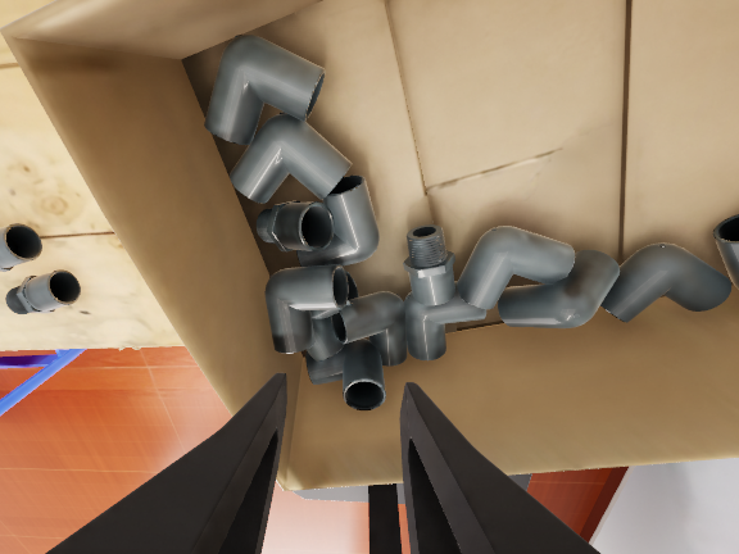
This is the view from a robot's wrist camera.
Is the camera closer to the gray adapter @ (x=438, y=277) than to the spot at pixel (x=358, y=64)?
no
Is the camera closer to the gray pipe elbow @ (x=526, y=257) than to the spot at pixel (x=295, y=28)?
no
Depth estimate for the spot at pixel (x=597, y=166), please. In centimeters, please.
approx. 22.2 cm
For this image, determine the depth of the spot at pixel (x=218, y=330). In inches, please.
approx. 6.6 in
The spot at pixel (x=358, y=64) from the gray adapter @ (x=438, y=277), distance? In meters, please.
approx. 0.119 m
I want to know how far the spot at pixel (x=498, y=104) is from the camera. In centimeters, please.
approx. 20.4 cm
